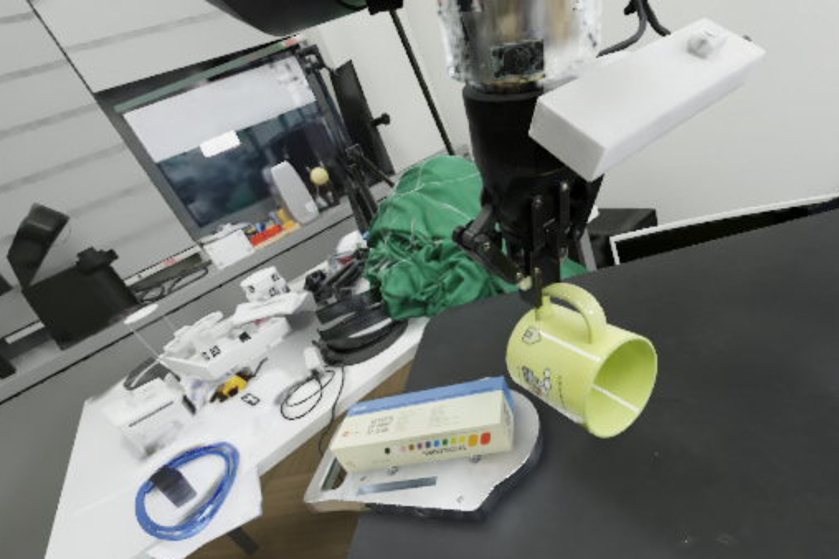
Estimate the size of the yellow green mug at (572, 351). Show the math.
True size ≈ 12.5 cm
Edges: (522, 317), (647, 401)
Apparent size = √((647 − 522)² + (401 − 317)²) = 151 px
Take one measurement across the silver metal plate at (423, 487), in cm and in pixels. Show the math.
True size ≈ 28.4 cm
Edges: (305, 492), (543, 446)
Apparent size = √((543 − 305)² + (492 − 446)²) = 242 px
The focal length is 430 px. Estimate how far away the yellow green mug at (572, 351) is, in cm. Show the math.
Distance = focal length × true size / apparent size = 430 × 12.5 / 151 = 35.6 cm
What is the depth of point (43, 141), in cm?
149.1
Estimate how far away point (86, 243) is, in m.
1.60
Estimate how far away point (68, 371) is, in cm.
141.7
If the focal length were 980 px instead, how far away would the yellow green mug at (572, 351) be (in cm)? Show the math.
Distance = focal length × true size / apparent size = 980 × 12.5 / 151 = 81.1 cm
